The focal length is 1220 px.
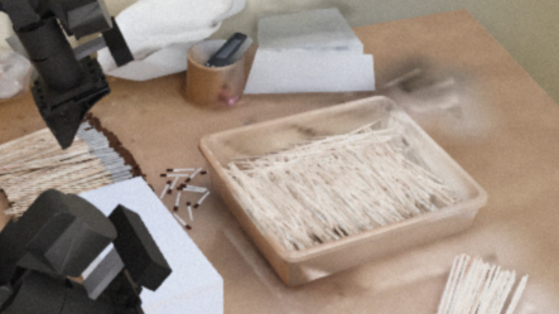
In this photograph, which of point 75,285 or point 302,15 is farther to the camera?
point 302,15

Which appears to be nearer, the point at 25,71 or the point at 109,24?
the point at 109,24

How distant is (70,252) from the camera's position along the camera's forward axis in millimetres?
1042

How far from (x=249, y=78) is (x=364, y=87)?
19.0 cm

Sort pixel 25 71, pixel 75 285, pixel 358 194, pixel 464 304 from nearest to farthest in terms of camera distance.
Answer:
pixel 75 285, pixel 464 304, pixel 358 194, pixel 25 71

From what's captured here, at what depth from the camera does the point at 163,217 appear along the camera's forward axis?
158.1 cm

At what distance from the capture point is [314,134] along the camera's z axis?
185.4 cm

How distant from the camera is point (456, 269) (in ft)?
5.36

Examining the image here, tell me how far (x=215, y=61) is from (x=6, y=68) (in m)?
0.33

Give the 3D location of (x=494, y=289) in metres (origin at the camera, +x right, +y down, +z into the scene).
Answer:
(0.283, 0.175, 1.602)

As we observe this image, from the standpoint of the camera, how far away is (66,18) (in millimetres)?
1634

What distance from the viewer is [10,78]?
1.94 m

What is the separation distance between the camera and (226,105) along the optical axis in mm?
1964

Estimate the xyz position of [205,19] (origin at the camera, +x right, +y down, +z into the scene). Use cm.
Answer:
(-12.2, -22.6, 200.9)

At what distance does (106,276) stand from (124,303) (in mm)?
38

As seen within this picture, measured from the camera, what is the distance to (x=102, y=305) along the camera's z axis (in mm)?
1109

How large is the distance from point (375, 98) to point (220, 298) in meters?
0.50
